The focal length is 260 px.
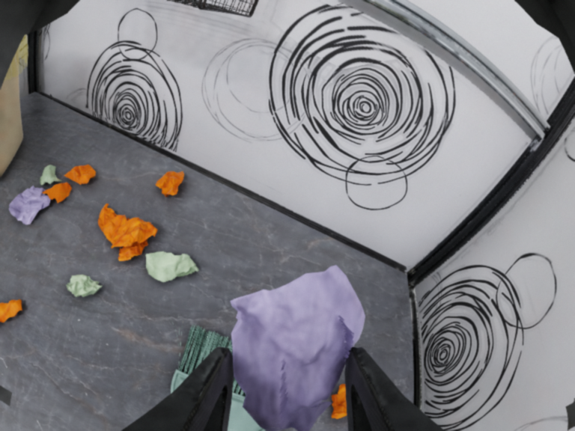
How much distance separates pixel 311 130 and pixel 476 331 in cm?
45.4

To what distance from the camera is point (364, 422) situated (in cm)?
6.9

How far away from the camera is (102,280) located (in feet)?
0.886

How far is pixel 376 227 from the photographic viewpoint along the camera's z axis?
53.2 centimetres

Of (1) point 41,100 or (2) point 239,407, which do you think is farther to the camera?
(1) point 41,100

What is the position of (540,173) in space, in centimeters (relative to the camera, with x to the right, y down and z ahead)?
(45.3, -7.6, 30.9)

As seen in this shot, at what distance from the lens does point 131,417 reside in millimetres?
180

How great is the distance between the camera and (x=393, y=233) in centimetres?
53.1

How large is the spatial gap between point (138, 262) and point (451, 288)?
1.824 feet

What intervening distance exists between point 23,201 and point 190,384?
0.436 m

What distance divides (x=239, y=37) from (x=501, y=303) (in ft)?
2.024

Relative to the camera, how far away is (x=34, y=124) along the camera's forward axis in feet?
1.229

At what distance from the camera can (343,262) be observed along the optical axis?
1.540 feet

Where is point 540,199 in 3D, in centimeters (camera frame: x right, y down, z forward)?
(43.0, -2.7, 29.7)

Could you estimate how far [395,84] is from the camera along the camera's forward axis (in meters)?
0.358

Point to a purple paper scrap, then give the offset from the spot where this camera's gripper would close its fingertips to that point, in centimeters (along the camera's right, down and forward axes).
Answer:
[281,381], offset (-0.3, 0.2, -1.0)

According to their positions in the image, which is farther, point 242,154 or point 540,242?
point 242,154

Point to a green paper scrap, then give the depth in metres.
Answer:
(171, 269), 0.318 metres

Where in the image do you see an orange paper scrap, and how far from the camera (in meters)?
(15, 308), 0.174 meters

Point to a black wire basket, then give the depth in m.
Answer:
[200, 2], 0.186 m

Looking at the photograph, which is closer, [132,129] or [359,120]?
[359,120]
